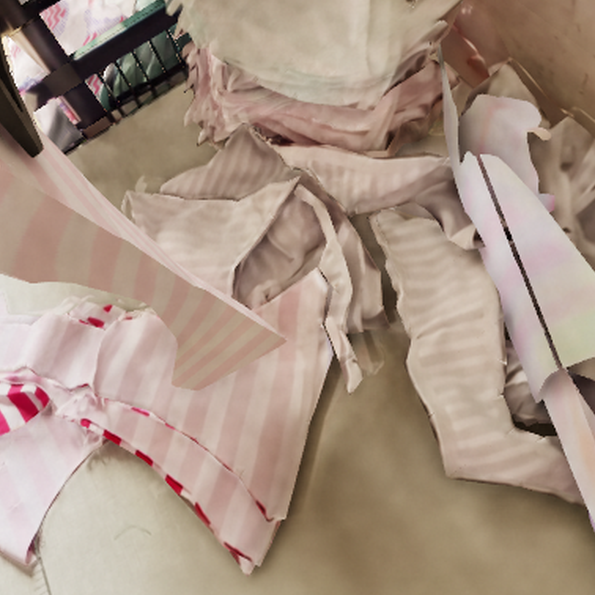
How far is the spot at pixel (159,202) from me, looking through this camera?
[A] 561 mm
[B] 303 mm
[A]
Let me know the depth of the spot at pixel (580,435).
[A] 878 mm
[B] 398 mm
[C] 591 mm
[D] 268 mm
[B]
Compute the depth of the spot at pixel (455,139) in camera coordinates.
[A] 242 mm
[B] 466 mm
[B]
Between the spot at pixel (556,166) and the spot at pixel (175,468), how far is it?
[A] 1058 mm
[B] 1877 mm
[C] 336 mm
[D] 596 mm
[C]
